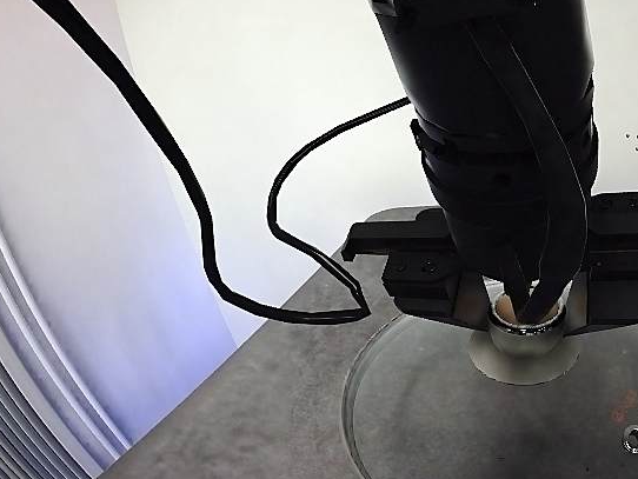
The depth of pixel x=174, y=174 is 110.6 centimetres.
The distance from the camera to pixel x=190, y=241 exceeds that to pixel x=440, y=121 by 112.2 centimetres.
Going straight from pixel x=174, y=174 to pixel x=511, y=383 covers 111.1 centimetres.
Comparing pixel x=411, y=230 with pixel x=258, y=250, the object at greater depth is pixel x=258, y=250.
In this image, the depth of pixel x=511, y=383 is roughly 17.6 centimetres.
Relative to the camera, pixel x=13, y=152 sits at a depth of 71.4 centimetres.
